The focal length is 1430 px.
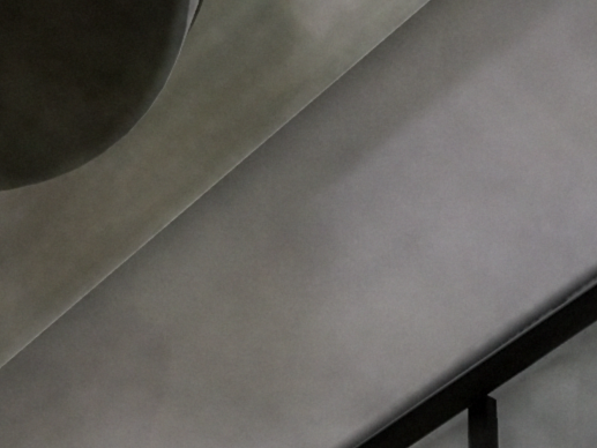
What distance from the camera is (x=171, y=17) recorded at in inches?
4.68

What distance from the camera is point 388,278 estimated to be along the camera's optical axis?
28.6 cm

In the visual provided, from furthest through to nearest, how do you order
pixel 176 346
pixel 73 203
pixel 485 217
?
pixel 176 346
pixel 485 217
pixel 73 203

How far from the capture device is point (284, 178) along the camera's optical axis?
0.277 m

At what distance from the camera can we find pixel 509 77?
0.855 ft

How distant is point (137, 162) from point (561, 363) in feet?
0.428

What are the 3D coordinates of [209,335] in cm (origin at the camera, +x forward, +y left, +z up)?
(29.8, 1.9, -2.3)

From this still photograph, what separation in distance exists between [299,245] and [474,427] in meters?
0.053

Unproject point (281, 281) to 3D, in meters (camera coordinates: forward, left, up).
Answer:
(0.289, 0.004, -0.012)

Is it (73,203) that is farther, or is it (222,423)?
(222,423)

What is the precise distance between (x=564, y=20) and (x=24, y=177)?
0.148 m

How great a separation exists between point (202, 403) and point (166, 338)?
18 millimetres

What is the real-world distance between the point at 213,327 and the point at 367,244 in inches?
1.53

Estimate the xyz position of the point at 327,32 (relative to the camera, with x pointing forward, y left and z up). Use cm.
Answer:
(21.8, -0.4, 2.9)

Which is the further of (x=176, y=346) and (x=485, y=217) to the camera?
(x=176, y=346)

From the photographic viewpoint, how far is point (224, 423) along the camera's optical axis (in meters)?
0.310

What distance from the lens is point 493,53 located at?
0.259 m

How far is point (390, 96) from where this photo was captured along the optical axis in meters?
0.265

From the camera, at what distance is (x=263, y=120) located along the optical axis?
226mm

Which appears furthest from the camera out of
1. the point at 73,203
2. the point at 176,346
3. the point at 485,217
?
the point at 176,346

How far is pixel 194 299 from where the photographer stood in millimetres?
294

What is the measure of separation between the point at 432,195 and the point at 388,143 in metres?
0.014
